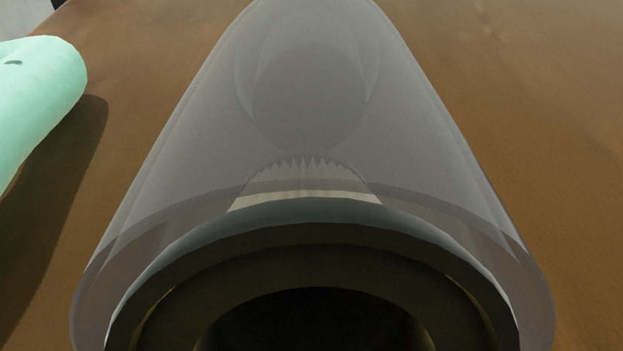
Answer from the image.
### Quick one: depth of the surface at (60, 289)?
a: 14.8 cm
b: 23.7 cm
a: 14.8 cm

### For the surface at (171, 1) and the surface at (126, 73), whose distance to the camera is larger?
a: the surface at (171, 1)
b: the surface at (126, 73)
a: the surface at (171, 1)

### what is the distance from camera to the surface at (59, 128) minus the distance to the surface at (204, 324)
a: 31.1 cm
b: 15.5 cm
b: 15.5 cm

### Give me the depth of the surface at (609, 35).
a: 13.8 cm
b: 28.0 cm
b: 28.0 cm

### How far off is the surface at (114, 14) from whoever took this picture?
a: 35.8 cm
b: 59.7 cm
a: 35.8 cm

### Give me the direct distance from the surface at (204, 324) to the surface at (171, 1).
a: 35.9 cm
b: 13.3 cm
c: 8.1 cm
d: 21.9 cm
a: 35.9 cm

